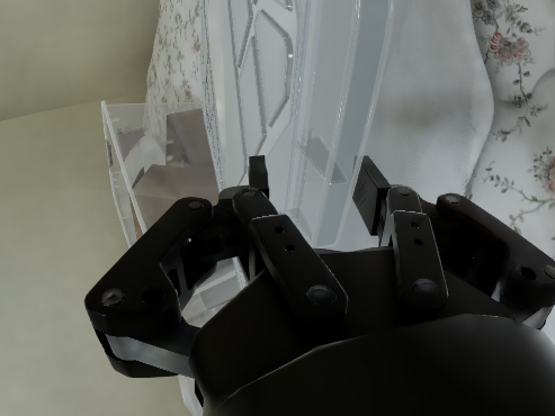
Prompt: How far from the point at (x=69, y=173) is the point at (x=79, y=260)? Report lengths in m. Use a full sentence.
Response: The distance from the point at (x=79, y=260) to the point at (x=69, y=173) is 0.43 meters.

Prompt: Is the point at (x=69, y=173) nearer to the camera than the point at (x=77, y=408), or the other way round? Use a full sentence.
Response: Between the point at (x=77, y=408) and the point at (x=69, y=173), the one that comes first in depth is the point at (x=77, y=408).

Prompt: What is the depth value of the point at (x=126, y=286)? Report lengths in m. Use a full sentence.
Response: In camera coordinates, the point at (x=126, y=286) has a depth of 0.08 meters.

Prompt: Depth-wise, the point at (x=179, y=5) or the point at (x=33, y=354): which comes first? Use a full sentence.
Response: Looking at the point at (x=179, y=5) and the point at (x=33, y=354), the camera sits closer to the point at (x=179, y=5).

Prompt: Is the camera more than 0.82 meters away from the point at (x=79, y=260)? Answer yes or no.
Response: yes

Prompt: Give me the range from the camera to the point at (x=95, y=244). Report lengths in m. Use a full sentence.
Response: The camera is separated from the point at (x=95, y=244) by 1.52 meters.

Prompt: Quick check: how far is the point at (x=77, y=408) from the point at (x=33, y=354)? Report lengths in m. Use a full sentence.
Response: From the point at (x=77, y=408) to the point at (x=33, y=354) it is 0.30 meters.

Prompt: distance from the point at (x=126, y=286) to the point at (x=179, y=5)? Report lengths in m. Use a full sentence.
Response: Measured point to point, the point at (x=126, y=286) and the point at (x=179, y=5) are 1.01 meters apart.

